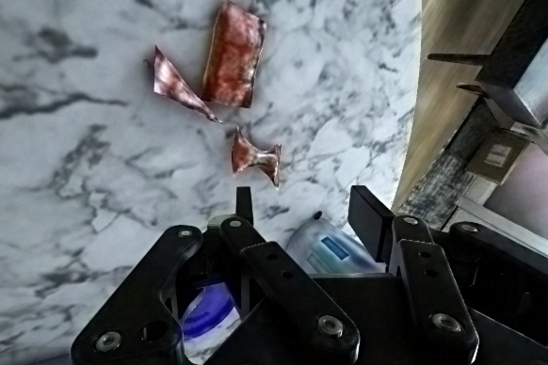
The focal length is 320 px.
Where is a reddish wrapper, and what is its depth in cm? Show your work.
Pixel: (230, 59)
Edge pixels: (225, 104), (243, 8)
Apparent span = √((243 - 225)² + (104 - 8)²) = 98 px
Actual span ≈ 6.1 cm
Depth = focal length × actual span / apparent span = 320 × 6.1 / 98 = 19.9 cm
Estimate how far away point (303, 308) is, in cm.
7.5
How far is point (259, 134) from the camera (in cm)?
26.0
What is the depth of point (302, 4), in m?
0.225
